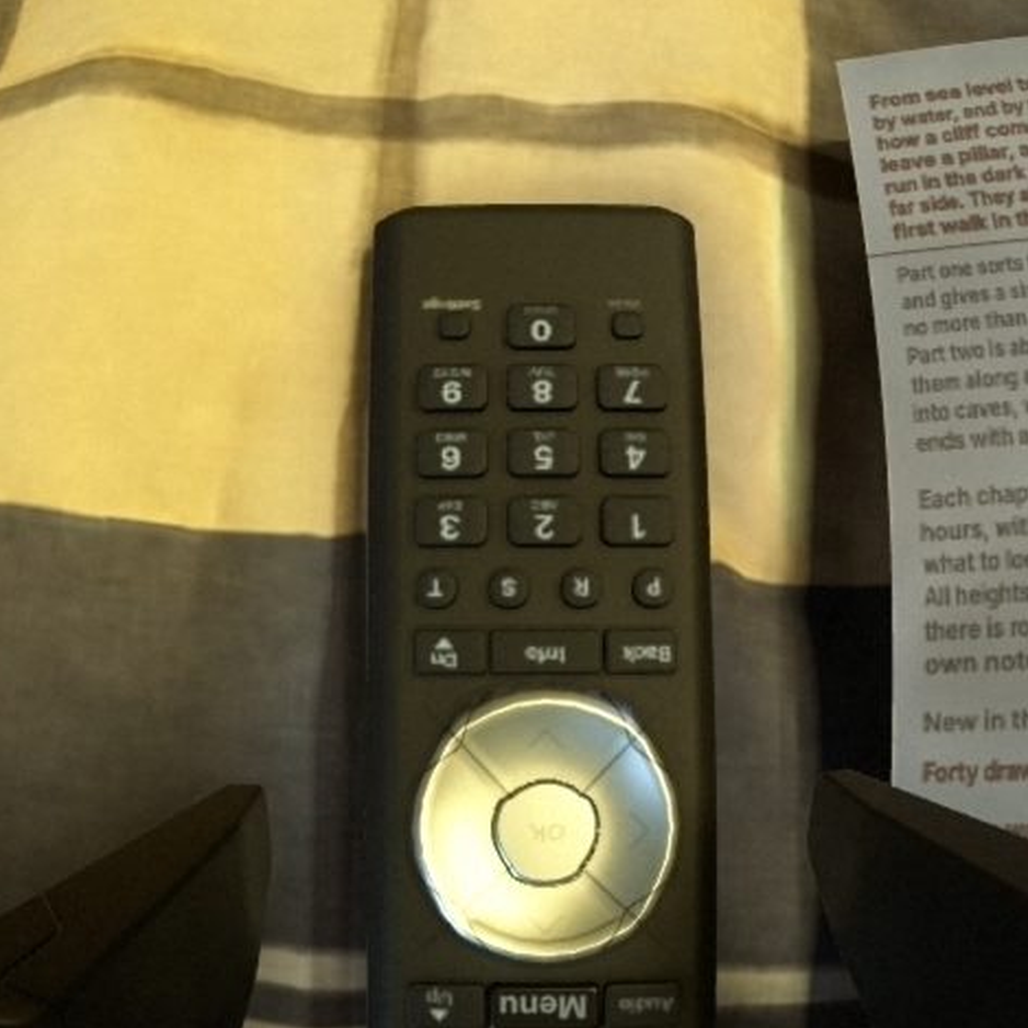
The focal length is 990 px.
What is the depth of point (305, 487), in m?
0.149
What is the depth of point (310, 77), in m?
0.156
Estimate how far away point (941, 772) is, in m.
0.119
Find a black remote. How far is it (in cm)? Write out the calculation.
Location: (500, 540)
Opposite edges: (366, 811), (716, 811)
Apparent size = 716 − 366 = 350 px
Real size ≈ 4.6 cm
Depth = focal length × real size ÷ apparent size = 990 × 4.6 ÷ 350 = 13.0 cm
